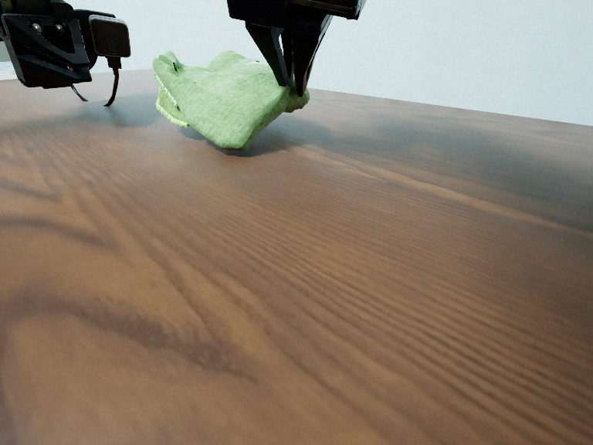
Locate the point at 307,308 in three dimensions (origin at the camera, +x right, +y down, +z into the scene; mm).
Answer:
(5, 38, 126)

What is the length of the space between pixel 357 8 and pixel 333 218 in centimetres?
13.9

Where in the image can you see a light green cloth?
[205,100]

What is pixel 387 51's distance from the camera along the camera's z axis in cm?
51.2

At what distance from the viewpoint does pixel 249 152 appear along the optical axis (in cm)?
28.9

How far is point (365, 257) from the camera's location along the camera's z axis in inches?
6.10

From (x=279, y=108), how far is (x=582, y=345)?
26.4cm

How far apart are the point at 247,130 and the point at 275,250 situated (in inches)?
6.00

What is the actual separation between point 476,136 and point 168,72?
1.166ft

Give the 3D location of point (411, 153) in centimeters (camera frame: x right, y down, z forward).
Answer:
(11.8, -7.0, 29.2)

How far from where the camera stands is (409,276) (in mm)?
143

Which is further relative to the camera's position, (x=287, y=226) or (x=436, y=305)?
(x=287, y=226)

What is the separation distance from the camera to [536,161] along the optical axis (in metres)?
0.278

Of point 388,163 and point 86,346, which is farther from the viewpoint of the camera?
point 388,163

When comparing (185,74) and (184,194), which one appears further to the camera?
(185,74)

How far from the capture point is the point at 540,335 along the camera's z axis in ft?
0.379

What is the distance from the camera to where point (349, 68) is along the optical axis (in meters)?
0.568

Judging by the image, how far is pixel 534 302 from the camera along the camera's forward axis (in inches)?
5.12
